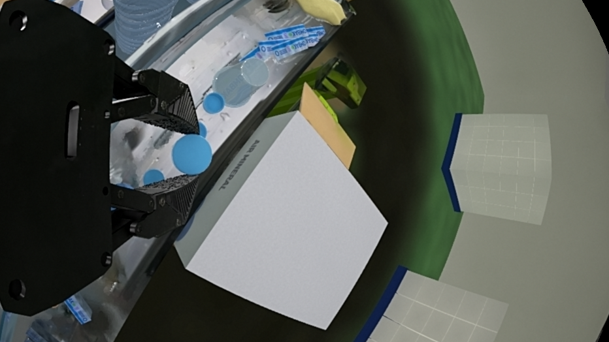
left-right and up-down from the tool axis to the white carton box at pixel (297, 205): 8.7cm right, 7.1cm down
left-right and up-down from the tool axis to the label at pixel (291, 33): 7.8cm right, 25.3cm up
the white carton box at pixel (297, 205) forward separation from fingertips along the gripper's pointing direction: 15.1cm
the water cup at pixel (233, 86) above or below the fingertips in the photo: above
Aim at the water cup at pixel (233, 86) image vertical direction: up
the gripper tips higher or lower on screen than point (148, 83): lower
